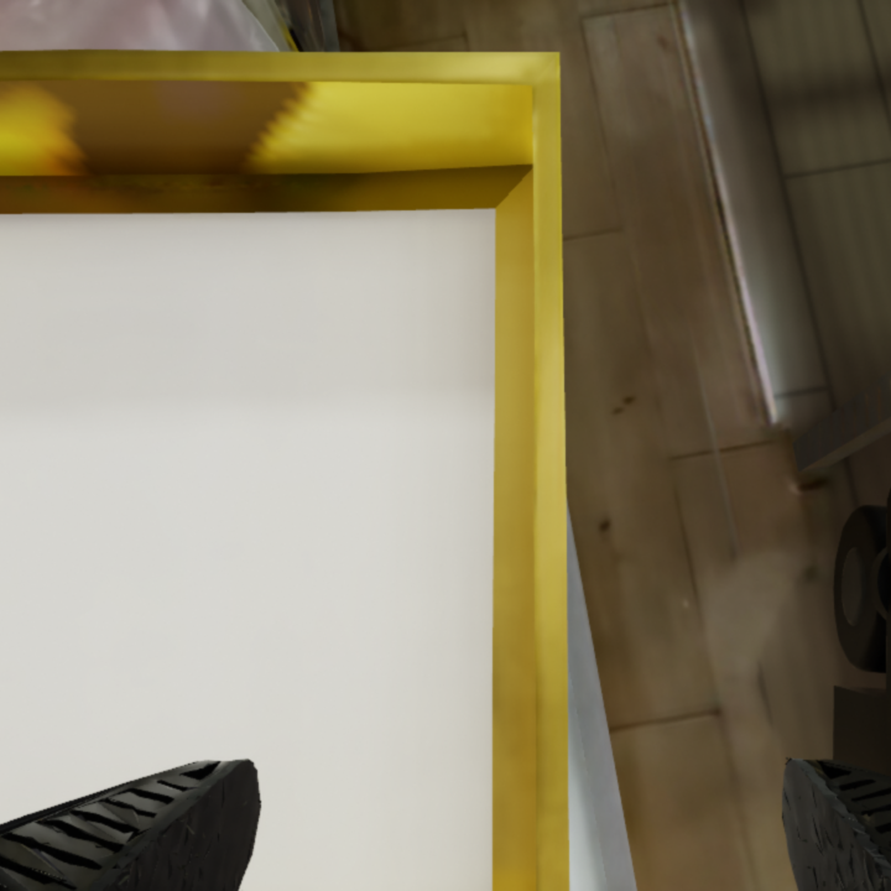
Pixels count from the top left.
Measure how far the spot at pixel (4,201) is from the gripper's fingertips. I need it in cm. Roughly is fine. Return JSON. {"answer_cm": 29}
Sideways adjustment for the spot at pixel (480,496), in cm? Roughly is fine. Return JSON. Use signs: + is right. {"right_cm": -2}
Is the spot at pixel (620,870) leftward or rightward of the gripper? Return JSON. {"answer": "right"}
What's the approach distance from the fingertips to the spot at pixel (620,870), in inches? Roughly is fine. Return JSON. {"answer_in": 6}
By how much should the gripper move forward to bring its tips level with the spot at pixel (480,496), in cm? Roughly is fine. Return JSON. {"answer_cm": 18}
